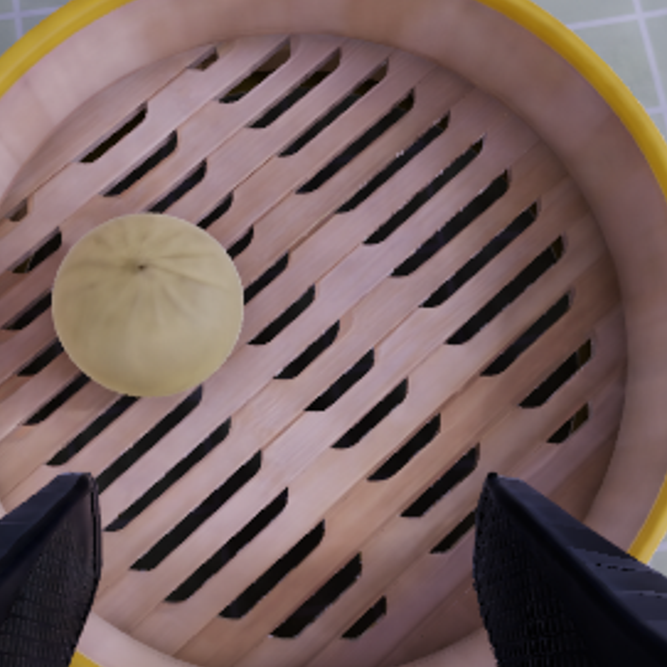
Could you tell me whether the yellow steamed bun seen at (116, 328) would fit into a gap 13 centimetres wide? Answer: yes
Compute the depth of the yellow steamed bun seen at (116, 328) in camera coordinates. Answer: 17.2 centimetres
